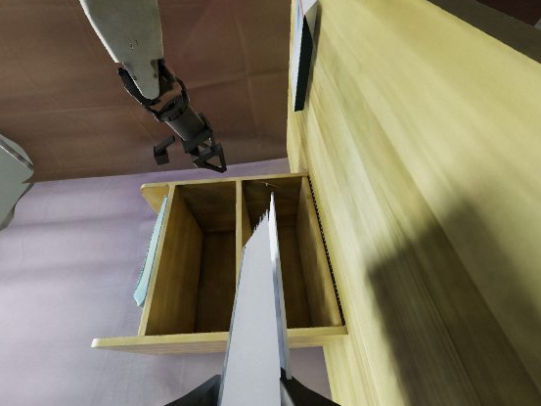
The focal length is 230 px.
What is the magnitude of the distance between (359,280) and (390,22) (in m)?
0.262

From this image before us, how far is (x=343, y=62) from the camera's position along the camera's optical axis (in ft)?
0.898

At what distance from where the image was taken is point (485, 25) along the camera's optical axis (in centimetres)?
11.3

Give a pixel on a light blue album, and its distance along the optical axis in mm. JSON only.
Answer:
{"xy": [143, 279], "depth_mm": 402}

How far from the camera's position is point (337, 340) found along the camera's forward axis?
42.3 centimetres

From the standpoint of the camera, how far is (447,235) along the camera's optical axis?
14.4 cm

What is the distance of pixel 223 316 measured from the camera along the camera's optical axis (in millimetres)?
594

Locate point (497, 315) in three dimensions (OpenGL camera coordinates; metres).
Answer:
(0.110, -0.055, -0.118)

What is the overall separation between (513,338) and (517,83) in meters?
0.114

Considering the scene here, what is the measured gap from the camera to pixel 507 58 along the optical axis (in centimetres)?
10.0

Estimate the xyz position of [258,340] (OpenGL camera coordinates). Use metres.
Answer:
(-0.005, -0.055, -0.092)

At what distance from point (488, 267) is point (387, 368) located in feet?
0.583

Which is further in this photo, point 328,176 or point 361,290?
point 328,176

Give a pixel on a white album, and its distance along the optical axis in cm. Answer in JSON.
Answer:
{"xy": [250, 380], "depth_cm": 8.6}

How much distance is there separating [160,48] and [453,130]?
380 millimetres

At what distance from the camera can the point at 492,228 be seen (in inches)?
4.55

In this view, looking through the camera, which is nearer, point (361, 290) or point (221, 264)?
point (361, 290)

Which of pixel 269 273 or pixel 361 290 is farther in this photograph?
pixel 361 290

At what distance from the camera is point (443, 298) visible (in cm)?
15.3
